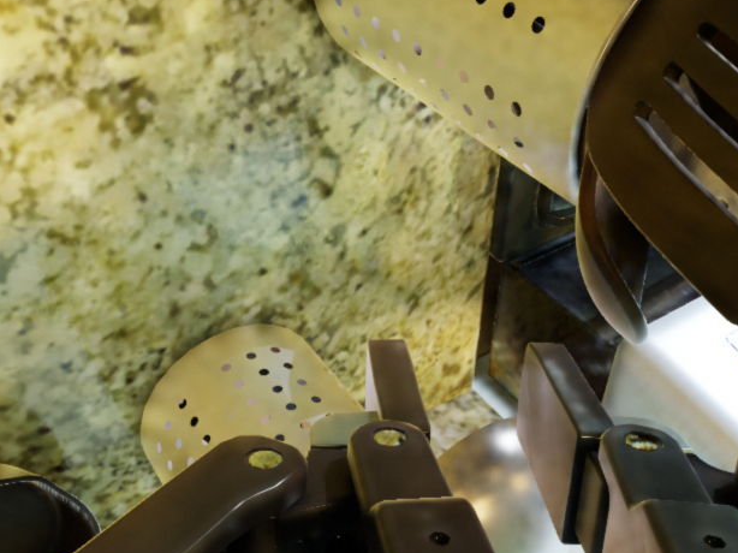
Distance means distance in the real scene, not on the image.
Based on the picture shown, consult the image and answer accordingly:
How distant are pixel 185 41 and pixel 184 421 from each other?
200 mm

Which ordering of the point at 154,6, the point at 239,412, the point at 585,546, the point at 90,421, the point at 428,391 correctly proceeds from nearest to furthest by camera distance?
the point at 585,546
the point at 154,6
the point at 239,412
the point at 90,421
the point at 428,391

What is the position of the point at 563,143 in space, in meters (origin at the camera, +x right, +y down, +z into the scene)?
(0.066, -0.045, 0.291)

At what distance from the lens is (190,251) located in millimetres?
450

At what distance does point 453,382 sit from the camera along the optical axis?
2.193 feet

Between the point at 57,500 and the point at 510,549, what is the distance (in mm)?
289

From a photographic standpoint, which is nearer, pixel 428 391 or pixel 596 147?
pixel 596 147

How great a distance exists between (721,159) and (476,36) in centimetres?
11.8

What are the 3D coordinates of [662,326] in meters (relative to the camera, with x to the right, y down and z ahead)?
(0.180, 0.031, 0.524)

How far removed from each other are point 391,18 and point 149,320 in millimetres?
211

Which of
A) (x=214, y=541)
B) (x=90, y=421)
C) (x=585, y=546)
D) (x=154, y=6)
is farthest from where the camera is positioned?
(x=90, y=421)

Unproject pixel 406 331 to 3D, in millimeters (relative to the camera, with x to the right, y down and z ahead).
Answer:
(26, 38, 596)

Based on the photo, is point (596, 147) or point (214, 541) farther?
point (596, 147)

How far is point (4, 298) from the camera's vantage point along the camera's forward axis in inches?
15.82

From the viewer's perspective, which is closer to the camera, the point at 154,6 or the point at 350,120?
the point at 154,6

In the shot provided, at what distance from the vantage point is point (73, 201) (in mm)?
395

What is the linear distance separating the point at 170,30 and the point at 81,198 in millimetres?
88

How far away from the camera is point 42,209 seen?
38.8 cm

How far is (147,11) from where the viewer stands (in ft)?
1.199

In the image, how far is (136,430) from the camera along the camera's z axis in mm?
499

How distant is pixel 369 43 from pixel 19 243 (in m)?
0.184

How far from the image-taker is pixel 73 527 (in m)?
0.486

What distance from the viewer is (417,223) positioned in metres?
0.540
